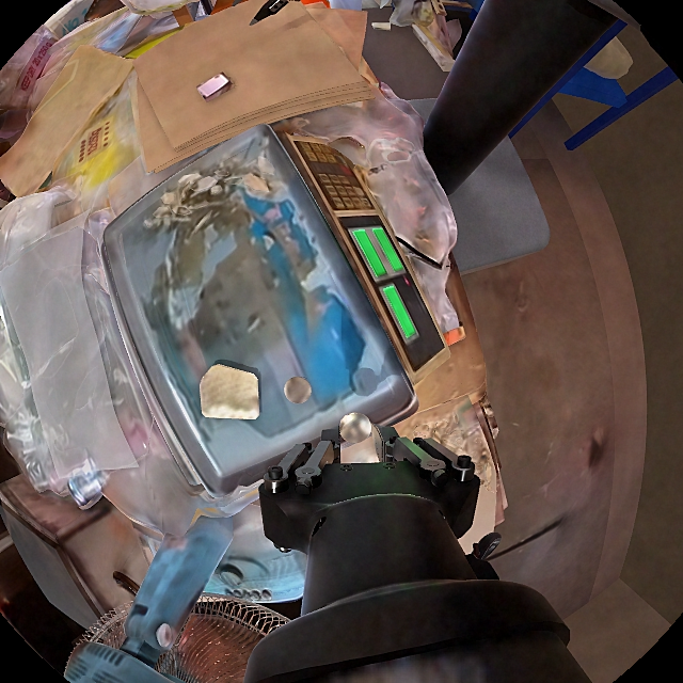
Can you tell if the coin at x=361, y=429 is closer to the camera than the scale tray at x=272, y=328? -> yes
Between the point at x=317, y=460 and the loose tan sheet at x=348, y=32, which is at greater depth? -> The loose tan sheet at x=348, y=32, it's more distant.
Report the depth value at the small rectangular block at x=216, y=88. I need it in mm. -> Looks like 290 millimetres.
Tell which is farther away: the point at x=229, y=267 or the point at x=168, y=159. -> The more distant is the point at x=168, y=159.
